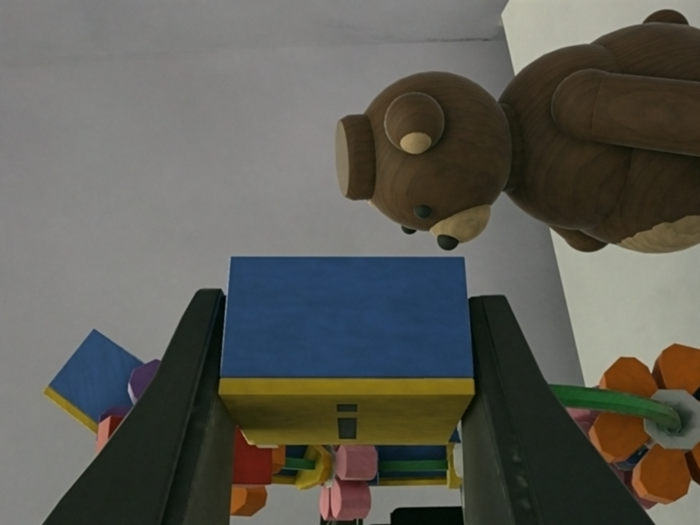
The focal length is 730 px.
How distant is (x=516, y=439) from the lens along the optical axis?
113 millimetres

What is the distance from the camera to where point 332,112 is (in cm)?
74.1

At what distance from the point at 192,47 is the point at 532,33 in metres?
0.337

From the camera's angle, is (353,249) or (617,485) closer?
(617,485)

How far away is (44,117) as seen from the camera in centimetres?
70.1

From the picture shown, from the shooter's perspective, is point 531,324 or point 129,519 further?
point 531,324

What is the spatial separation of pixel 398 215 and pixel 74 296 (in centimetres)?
43.0

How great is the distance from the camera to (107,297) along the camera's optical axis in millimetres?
654

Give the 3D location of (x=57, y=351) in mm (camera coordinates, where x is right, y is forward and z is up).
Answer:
(-255, 635, -78)

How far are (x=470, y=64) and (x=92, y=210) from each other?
1.377 ft

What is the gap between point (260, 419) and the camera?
0.449ft

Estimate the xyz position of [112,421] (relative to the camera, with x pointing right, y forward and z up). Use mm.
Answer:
(-62, 188, -41)

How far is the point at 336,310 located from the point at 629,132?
204 millimetres

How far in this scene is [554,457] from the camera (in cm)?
11.0

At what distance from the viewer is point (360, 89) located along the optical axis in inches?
29.74

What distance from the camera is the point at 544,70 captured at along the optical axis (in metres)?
0.318

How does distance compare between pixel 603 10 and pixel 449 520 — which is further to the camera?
pixel 603 10
